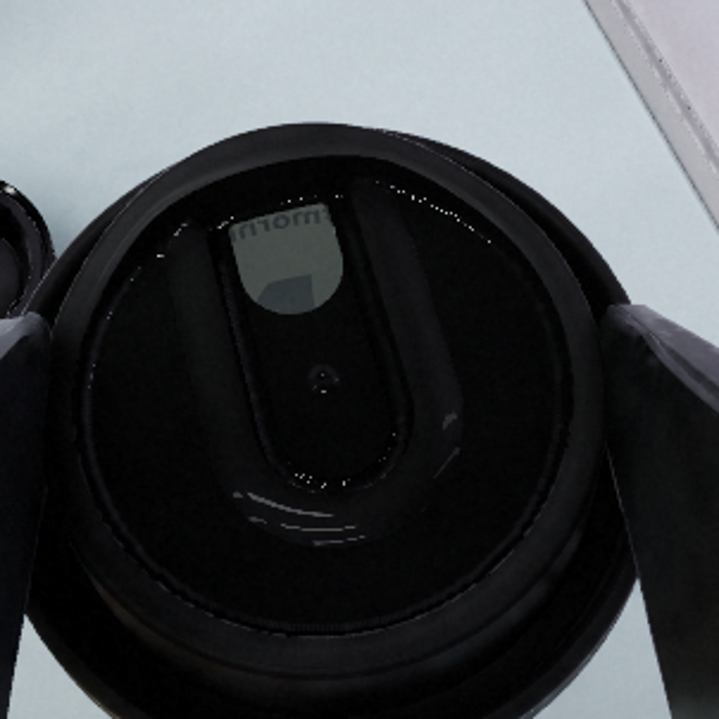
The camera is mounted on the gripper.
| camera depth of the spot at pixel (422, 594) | 5.6 inches |
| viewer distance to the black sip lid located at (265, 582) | 5.6 inches |
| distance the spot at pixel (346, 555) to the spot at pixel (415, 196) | 1.9 inches |
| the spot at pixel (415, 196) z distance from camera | 6.3 inches |
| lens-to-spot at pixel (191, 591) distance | 5.6 inches |
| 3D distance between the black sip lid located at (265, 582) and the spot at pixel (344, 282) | 1.6 inches |
